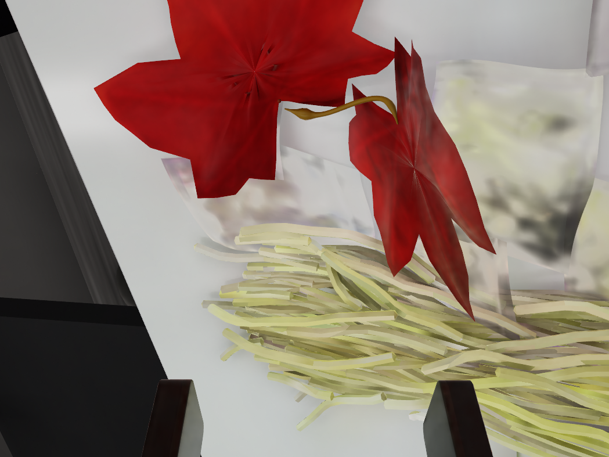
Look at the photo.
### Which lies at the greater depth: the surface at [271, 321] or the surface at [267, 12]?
The surface at [271, 321]

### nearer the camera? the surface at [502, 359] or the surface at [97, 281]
The surface at [502, 359]

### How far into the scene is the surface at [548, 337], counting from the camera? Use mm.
272 mm

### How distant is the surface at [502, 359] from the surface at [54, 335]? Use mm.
731 mm

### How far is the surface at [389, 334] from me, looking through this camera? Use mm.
286 mm

